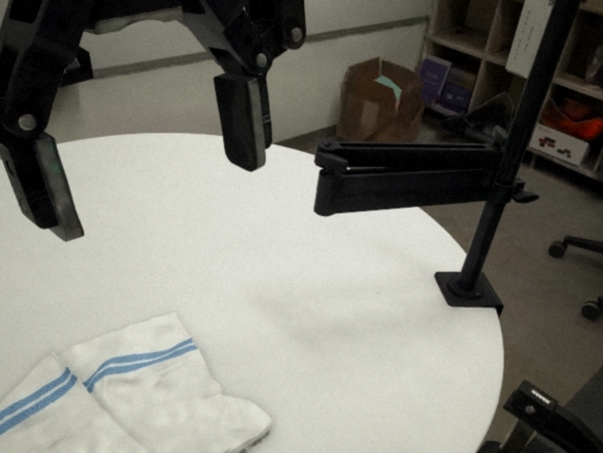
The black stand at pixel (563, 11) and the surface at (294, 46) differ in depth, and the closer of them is the surface at (294, 46).
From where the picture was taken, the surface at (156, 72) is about 204.8 centimeters away.
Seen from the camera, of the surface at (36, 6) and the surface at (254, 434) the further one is the surface at (254, 434).
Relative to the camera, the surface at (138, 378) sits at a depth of 67.3 centimeters.
